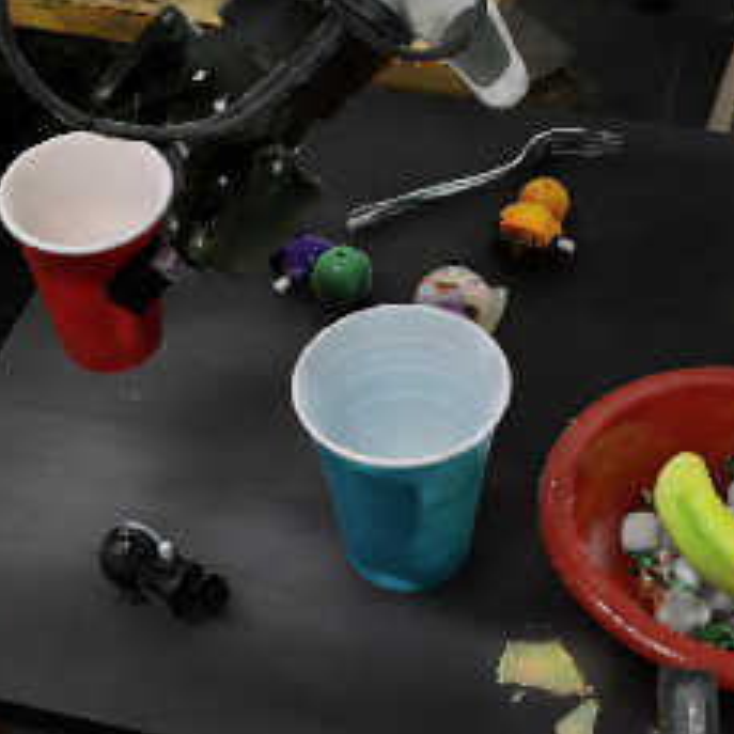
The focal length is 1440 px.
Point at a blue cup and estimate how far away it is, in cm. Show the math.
Pixel: (392, 447)
Endpoints: (352, 565), (423, 305)
Span in pixels = √((423 - 352)² + (565 - 305)²) = 270 px
Real span ≈ 13.3 cm
Depth = focal length × real span / span in pixels = 1440 × 13.3 / 270 = 70.9 cm
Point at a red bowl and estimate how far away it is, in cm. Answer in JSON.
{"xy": [581, 492], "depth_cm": 68.2}
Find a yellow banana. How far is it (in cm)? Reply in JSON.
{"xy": [697, 514], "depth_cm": 66.5}
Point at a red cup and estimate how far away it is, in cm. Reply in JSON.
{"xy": [62, 209], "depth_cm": 67.7}
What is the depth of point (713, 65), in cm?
220.7
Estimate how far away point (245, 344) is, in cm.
81.6
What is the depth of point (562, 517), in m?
0.657
